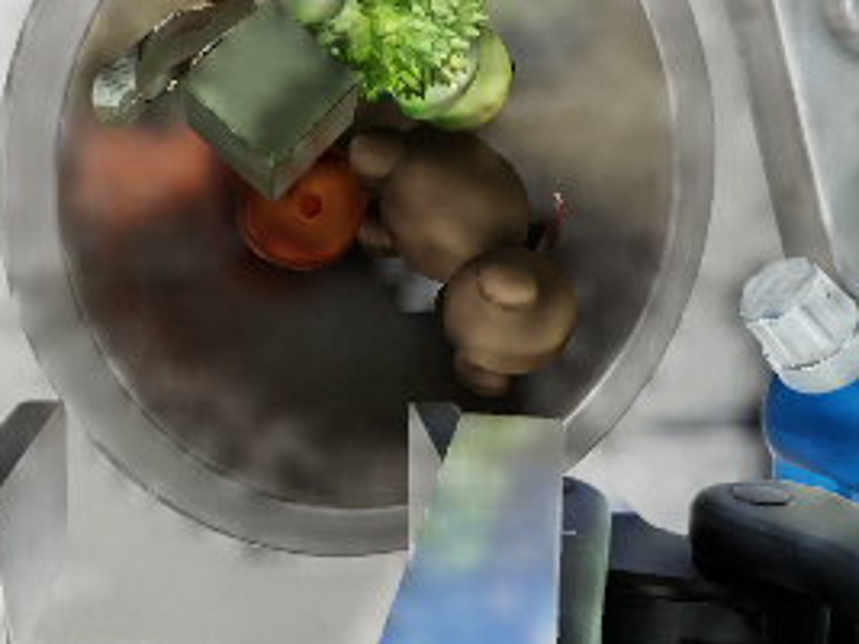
I'd like to know the vertical offset, gripper frame, from my fingers' line to the dark green cube at (281, 104).
up: 4.8 centimeters
sideways move needed to align with the brown wavy strip at (114, 91)?
left: 3.0 centimeters
How big a vertical shift, in the gripper's frame, aims the gripper at the orange-red disc at (268, 227)?
up: 1.8 centimeters
from the fingertips, is the point at (281, 606) under 7 centimeters away
(yes/no)
no
Compute the distance from the fingertips to the point at (278, 397).
13.5 centimeters
How far forward, along the gripper's axis, is the dark green cube at (281, 104) from the tips of the jaws?
11.4 centimeters
Would moving the gripper 5 centimeters in its pointing direction leave it still before the brown wavy strip at (114, 91)? (yes/no)
yes
